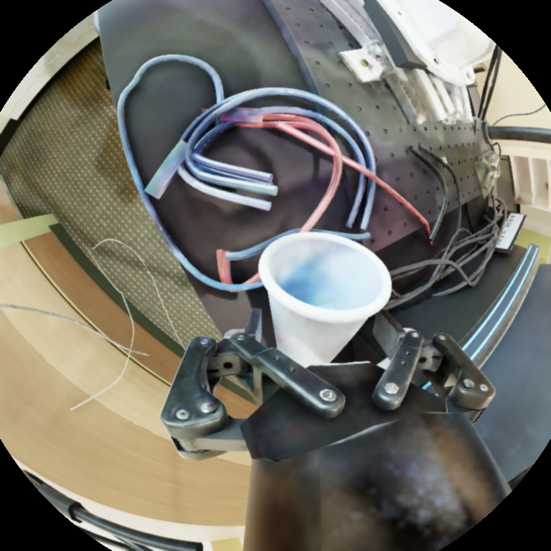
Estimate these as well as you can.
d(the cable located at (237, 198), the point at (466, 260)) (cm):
28.4
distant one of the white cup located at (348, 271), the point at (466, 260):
point at (466, 260)
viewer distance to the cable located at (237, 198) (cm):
12.4
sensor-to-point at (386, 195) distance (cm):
18.8
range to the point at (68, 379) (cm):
32.4
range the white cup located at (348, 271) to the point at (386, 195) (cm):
9.3
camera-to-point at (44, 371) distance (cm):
27.0
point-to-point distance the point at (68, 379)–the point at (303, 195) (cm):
63.7
